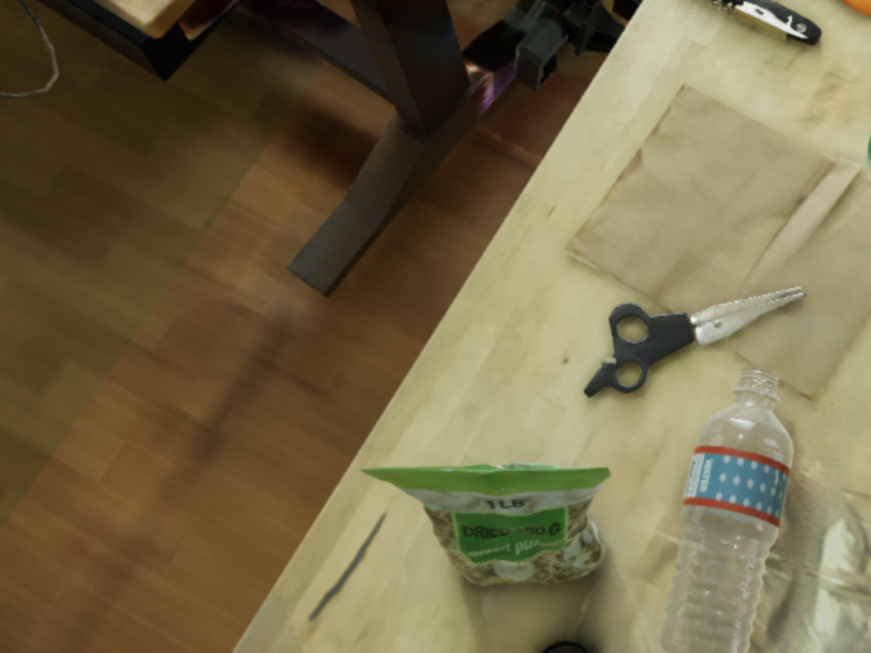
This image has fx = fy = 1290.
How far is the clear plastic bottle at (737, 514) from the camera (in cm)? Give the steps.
Real span ≈ 6.4 cm
Endpoints: (681, 503), (781, 523)
Span in pixels = √((781 − 681)² + (523 − 503)²) = 102 px
Depth = focal length × real span / span in pixels = 1290 × 6.4 / 102 = 80.9 cm
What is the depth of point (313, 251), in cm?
182.1
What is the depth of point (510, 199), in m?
1.96
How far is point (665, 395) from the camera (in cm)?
89.7
